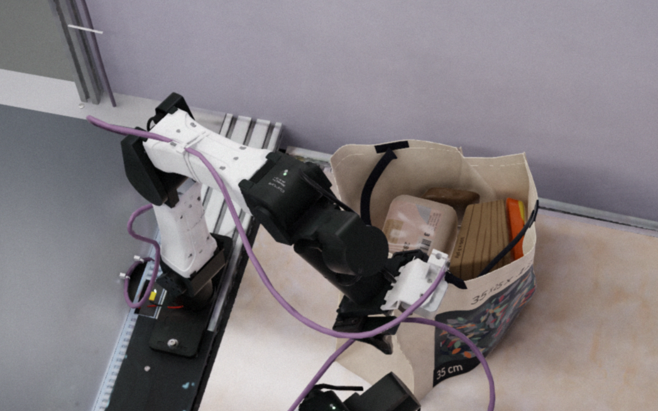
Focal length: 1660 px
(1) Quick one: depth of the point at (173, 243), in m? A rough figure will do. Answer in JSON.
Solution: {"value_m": 2.2}
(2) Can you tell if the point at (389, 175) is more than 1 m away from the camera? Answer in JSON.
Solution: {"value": true}
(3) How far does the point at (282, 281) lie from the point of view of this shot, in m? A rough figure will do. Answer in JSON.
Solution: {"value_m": 2.4}
